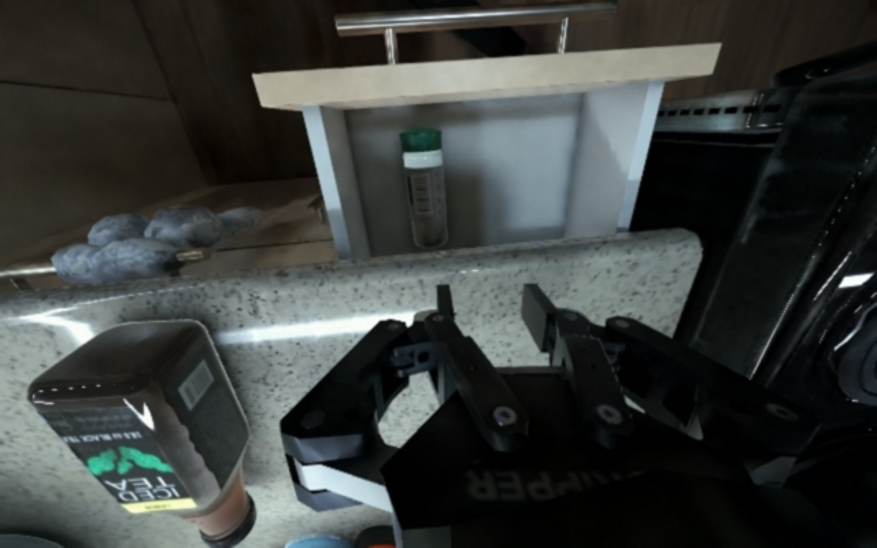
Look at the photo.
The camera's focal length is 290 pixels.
Which is closer to the gripper's fingertips, the grey dish cloth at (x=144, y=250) or the spot at (x=258, y=363)? Tell me briefly.
Answer:
I'd say the spot at (x=258, y=363).
Left of the end effector or right of it, where's the small spice jar @ (x=425, y=234)? Tell me briefly.
Answer:
Left, judging by the image.
Where does the spot at (x=63, y=351) sit, left or right, with respect to the gripper? Tell me briefly.
Answer:
Left for the spot at (x=63, y=351).
From the tips of the fingers, how far forward along the approach axis is the small spice jar @ (x=425, y=234)? Answer in m. Tell me briefly.
Answer:
The small spice jar @ (x=425, y=234): 0.149 metres.
how far left right up down to get on the spot at (x=689, y=251)
Answer in m. Tell me briefly.
Answer:
About 0.166 metres to the right and 0.011 metres up.
As the gripper's camera sees it, which way, up or down, to aim at the spot at (x=63, y=351)? Tell me briefly.
Answer:
Nudge it down.
